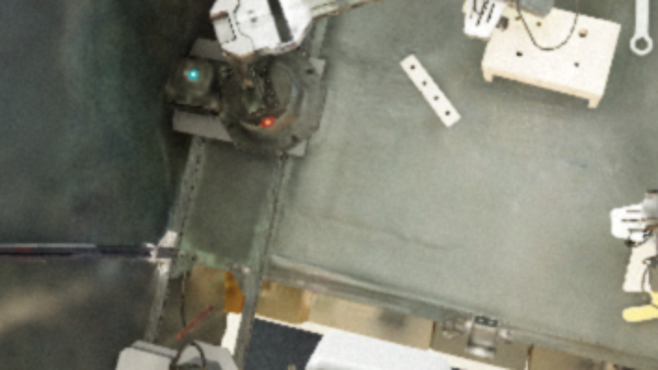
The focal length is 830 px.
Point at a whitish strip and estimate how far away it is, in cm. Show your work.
Pixel: (417, 73)
Endpoints: (407, 59), (454, 122)
Size in the image = √((454 - 407)² + (122 - 59)²) = 79 px
Physical size ≈ 14.8 cm
Depth = focal length × physical size / size in the image = 830 × 14.8 / 79 = 155.5 cm
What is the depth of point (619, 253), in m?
1.429
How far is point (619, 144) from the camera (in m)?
1.467
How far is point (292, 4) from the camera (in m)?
1.153
